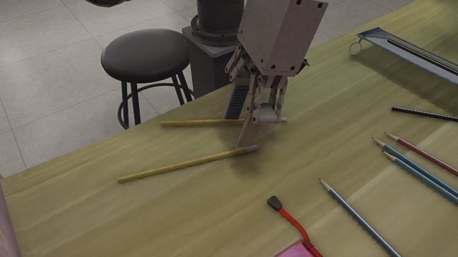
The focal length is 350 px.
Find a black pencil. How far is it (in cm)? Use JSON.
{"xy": [445, 67], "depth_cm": 57.7}
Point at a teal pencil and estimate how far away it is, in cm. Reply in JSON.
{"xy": [392, 150], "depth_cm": 46.6}
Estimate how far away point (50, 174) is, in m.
0.450
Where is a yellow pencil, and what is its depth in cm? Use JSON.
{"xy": [198, 160], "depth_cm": 46.0}
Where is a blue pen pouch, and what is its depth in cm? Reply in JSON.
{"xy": [374, 37], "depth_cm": 63.6}
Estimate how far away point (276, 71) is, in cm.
34.8
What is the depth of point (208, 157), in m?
0.463
